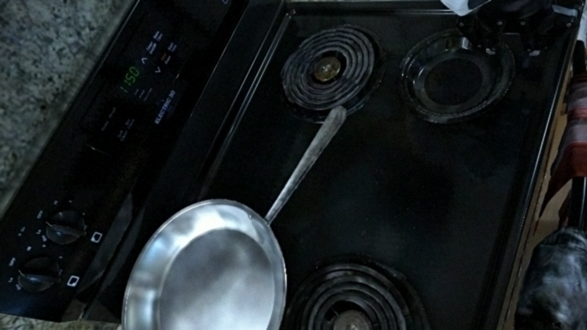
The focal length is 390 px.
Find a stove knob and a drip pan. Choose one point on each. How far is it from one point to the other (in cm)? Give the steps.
Stove knob: at (65, 221), depth ≈ 57.4 cm
Drip pan: at (497, 76), depth ≈ 63.1 cm
Difference in the image plane ≈ 70.2 cm
Depth difference = 63.1 - 57.4 = 5.7 cm
Total distance = √(difference in the image plane² + depth difference²) = √(70.2² + 5.7²) = 70.4 cm
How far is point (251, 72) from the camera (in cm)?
84.9
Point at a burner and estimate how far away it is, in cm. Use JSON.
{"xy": [301, 58], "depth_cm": 79.6}
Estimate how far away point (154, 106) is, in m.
0.661
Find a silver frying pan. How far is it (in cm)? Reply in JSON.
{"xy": [193, 286], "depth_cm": 68.2}
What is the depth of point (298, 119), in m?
0.756
